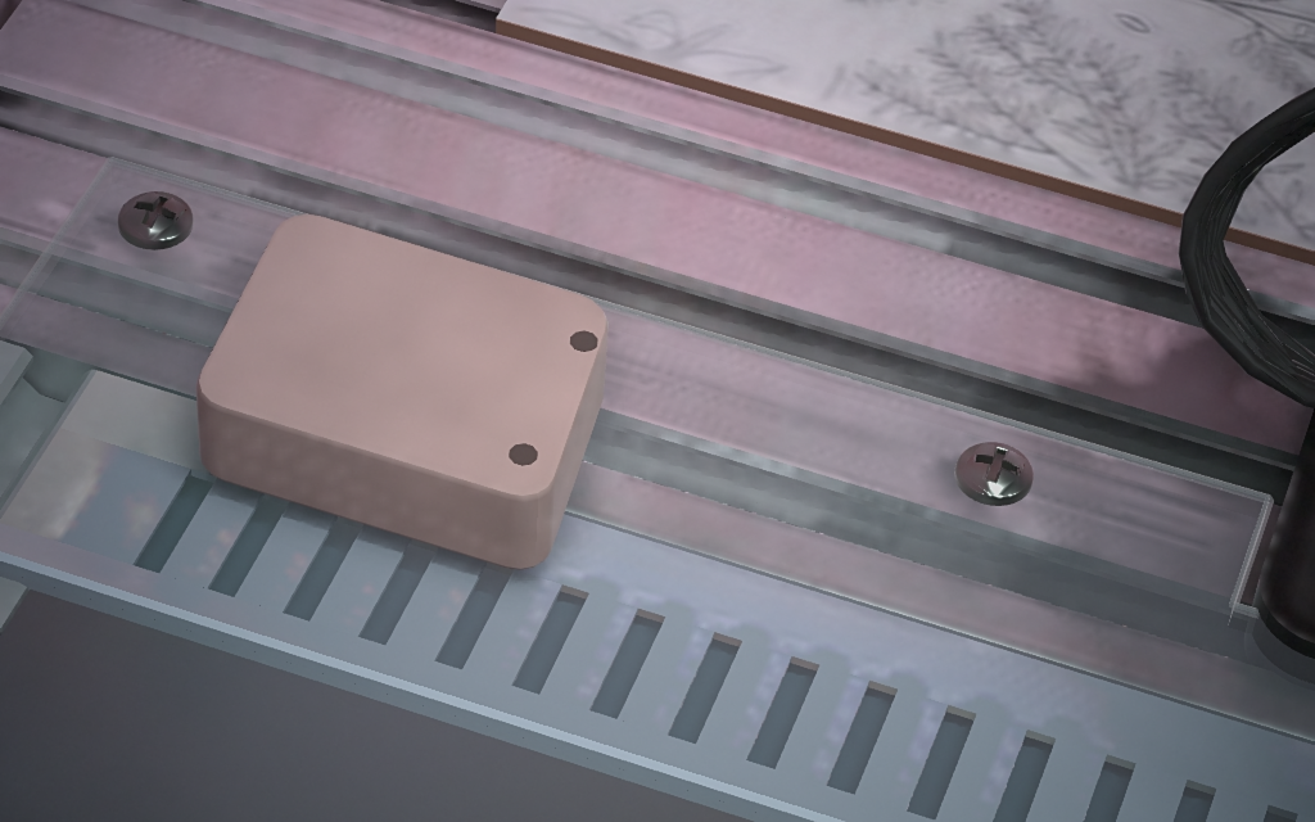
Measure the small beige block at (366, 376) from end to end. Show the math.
Physical size ~ 5.2 cm
Edges: (222, 332), (586, 444)
Apparent size = sqrt((586 - 222)**2 + (444 - 332)**2) = 381 px
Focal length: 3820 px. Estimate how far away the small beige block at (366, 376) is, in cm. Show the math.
Depth = focal length * physical size / apparent size = 3820 * 5.2 / 381 = 52.1 cm
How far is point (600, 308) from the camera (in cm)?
52.9
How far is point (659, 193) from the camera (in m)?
0.578
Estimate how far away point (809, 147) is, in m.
0.587
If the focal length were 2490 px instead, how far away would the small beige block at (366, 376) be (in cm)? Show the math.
Depth = focal length * physical size / apparent size = 2490 * 5.2 / 381 = 34.0 cm
